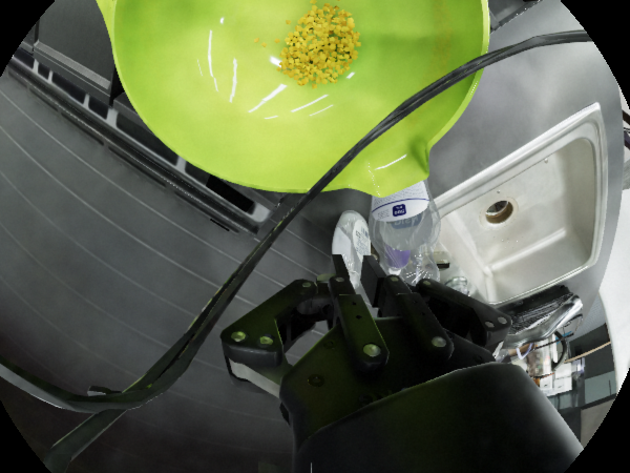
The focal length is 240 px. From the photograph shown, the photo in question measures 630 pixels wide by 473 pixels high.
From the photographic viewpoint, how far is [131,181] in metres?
0.252

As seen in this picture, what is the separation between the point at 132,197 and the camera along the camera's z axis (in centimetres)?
24.7

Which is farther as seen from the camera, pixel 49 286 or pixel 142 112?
pixel 49 286

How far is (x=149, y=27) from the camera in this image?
0.082 m

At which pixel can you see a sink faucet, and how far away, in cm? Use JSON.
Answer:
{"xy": [547, 331], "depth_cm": 26.0}

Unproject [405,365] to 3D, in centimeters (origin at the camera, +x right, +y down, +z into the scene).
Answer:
(3.1, 4.3, 6.8)

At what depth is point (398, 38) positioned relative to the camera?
0.356 ft

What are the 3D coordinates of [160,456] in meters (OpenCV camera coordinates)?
(-0.165, 0.239, 0.139)

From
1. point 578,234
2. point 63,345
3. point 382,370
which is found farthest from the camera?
point 578,234

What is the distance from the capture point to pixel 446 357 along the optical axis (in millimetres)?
65

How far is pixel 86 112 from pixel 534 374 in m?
1.476

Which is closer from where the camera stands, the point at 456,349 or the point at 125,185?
the point at 456,349

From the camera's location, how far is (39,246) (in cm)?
13.9

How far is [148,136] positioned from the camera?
0.219m

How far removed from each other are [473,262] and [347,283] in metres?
0.622

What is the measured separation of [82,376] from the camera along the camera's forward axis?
0.129 meters

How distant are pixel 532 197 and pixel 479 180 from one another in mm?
321

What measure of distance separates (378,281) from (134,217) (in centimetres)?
28.8
